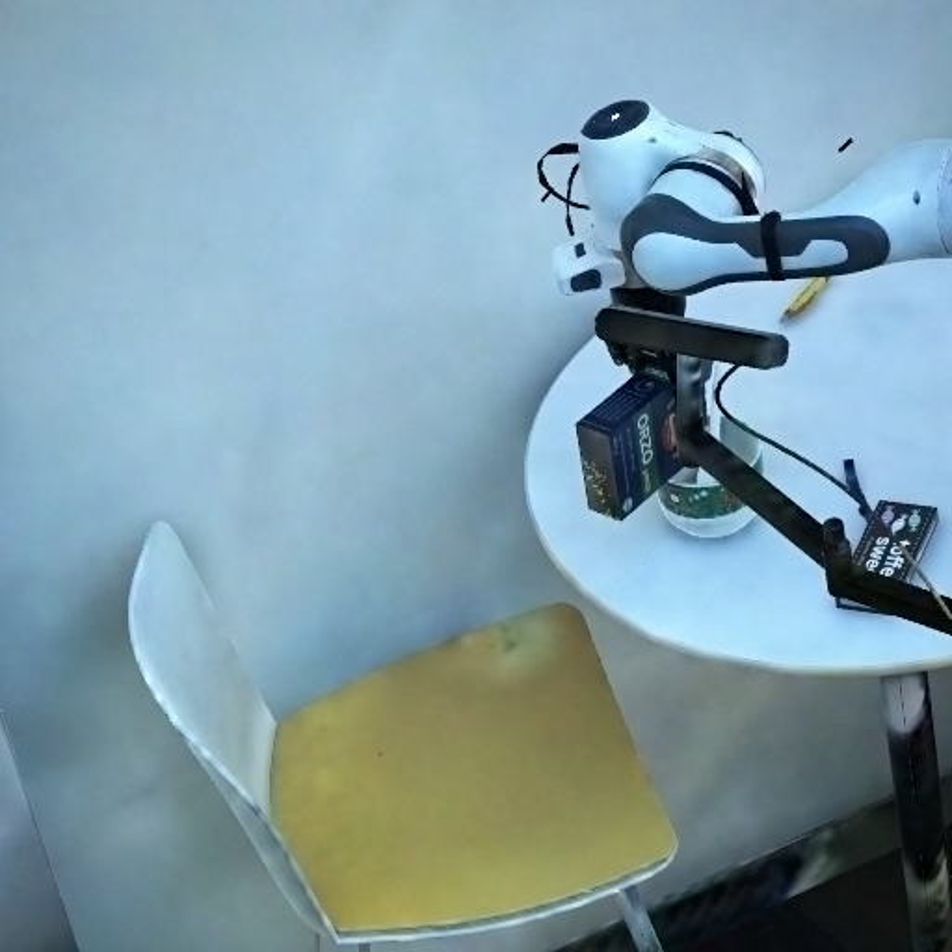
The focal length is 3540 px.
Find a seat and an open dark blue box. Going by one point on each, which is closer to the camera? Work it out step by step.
Seat: pixel (445, 740), depth ~ 404.2 cm
Open dark blue box: pixel (618, 432), depth ~ 354.1 cm
Compare the depths: 354.1 < 404.2
Closer: open dark blue box
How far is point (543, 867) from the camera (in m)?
3.846
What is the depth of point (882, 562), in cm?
367.9
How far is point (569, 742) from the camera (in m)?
3.991
